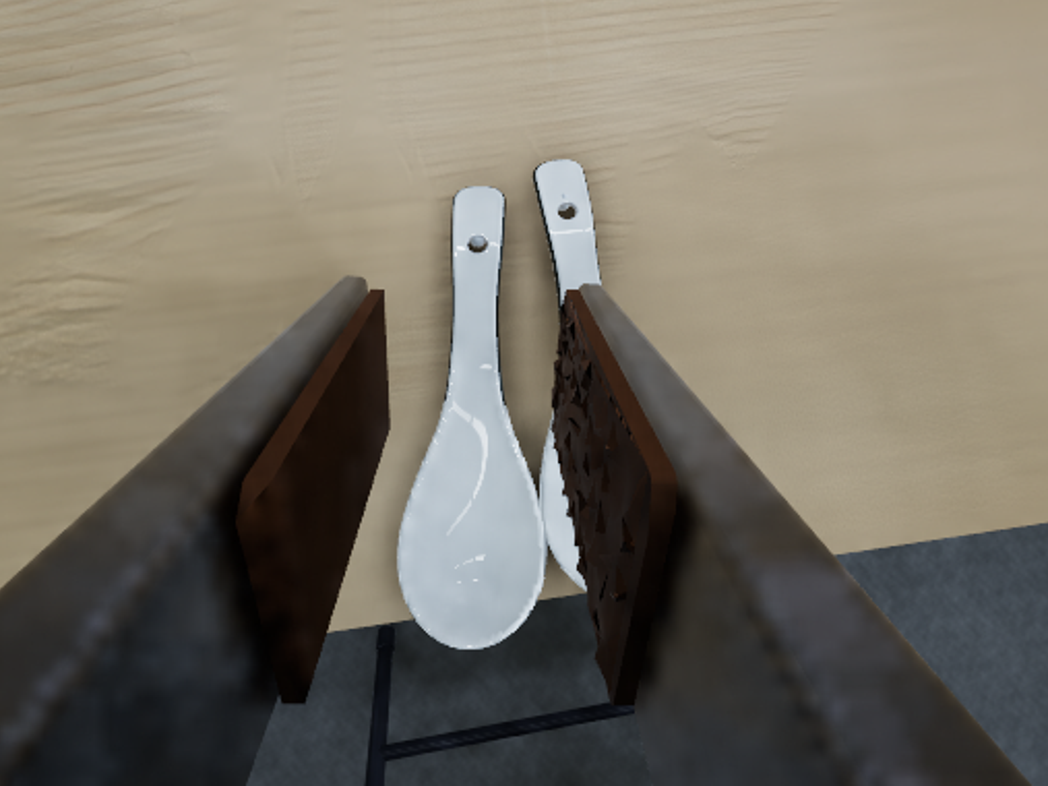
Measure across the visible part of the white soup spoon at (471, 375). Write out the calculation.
Physical size ≈ 13.6 cm
Endpoints: (471, 186), (471, 648)
Apparent size = 648 − 186 = 462 px
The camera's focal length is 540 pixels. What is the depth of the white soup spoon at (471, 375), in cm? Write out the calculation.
Distance from the camera = focal length × physical size ÷ apparent size = 540 × 13.6 ÷ 462 = 15.9 cm
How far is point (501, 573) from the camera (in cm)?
16.6
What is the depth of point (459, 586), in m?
0.17
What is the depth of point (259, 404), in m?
0.04
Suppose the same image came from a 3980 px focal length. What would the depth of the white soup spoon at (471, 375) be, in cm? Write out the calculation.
Distance from the camera = focal length × physical size ÷ apparent size = 3980 × 13.6 ÷ 462 = 117.2 cm
